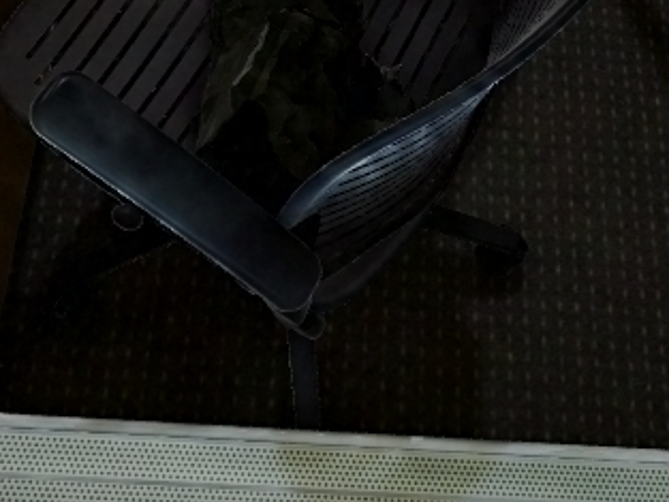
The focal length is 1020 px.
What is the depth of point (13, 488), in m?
0.760
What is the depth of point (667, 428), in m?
1.428
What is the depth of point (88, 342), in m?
1.397
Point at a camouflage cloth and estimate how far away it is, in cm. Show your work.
Location: (347, 95)
Endpoints: (201, 117), (362, 27)
Apparent span = sqrt((362 - 201)**2 + (117 - 27)**2) = 184 px
Real span ~ 20.0 cm
Distance from the camera = focal length * real span / apparent span = 1020 * 20.0 / 184 = 110.9 cm
